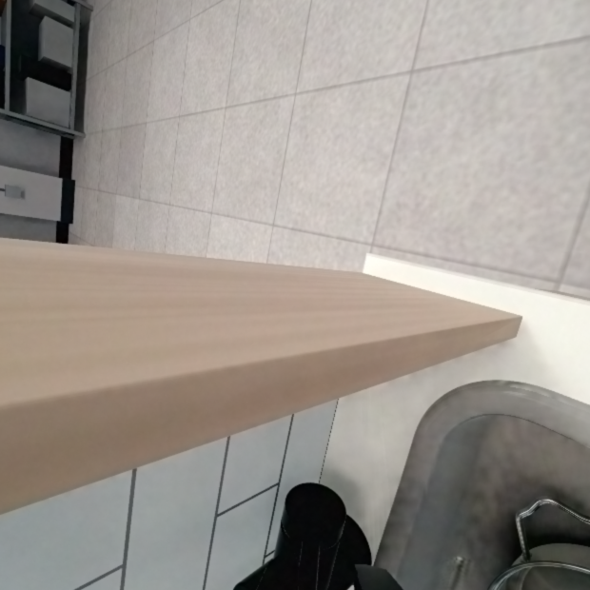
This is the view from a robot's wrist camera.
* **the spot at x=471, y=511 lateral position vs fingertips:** 8.9 cm right
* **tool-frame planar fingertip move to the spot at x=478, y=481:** 9.0 cm right, then 1.4 cm up
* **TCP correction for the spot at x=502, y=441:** 10.2 cm right, then 3.9 cm up
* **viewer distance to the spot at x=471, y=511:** 20.1 cm
